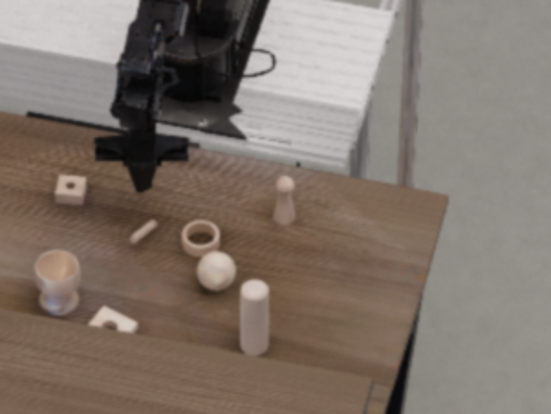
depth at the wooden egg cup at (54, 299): 3.63 m.
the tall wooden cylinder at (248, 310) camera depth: 3.55 m.
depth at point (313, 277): 3.68 m.
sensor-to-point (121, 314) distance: 3.64 m.
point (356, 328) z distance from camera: 3.63 m.
